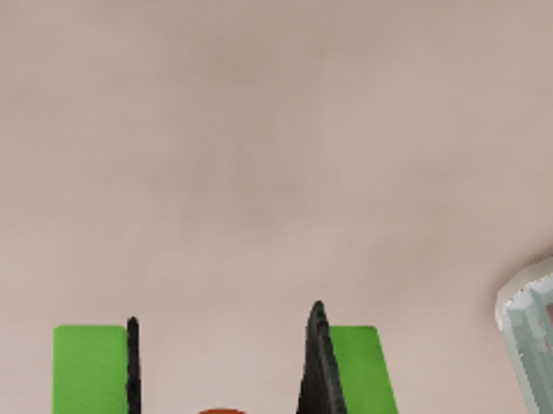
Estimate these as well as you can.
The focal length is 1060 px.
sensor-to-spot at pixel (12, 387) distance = 21.6cm
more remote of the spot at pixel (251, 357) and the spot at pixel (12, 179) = The spot at pixel (251, 357)
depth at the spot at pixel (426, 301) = 20.9cm
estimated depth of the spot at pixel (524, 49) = 16.4cm
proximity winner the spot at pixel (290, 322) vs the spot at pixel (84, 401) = The spot at pixel (84, 401)
